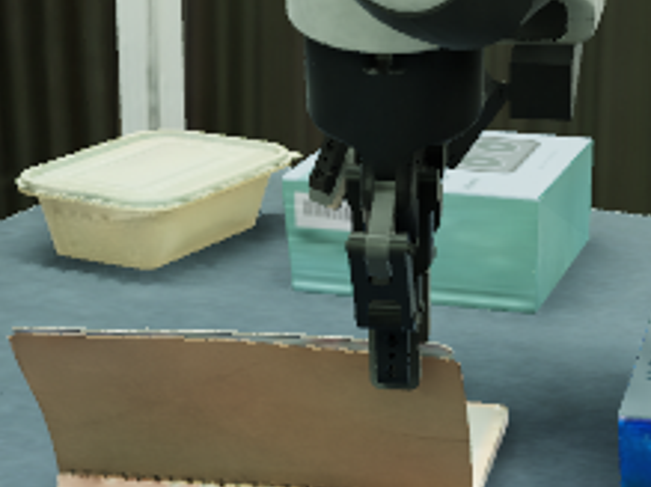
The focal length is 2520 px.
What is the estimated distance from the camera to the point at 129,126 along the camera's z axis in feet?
7.219

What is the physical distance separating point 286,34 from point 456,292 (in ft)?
2.258

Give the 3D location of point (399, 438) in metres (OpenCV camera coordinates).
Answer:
(0.035, 0.092, 1.188)

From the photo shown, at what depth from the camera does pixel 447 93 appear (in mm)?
1031

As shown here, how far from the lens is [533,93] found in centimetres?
100.5

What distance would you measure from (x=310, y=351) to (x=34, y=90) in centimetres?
107.9

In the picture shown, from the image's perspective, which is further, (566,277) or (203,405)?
(566,277)

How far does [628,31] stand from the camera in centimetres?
228.2

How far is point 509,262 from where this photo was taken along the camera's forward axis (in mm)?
1563

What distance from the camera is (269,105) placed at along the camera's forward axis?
2.231m

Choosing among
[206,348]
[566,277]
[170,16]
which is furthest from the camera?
[170,16]

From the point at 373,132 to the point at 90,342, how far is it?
0.189 metres

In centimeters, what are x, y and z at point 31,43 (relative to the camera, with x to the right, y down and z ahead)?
(-25.0, -17.0, 215.2)

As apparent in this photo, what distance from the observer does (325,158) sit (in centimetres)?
135.0

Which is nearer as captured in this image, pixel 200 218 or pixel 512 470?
pixel 512 470

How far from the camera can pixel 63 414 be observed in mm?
1212

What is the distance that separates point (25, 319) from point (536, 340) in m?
0.311
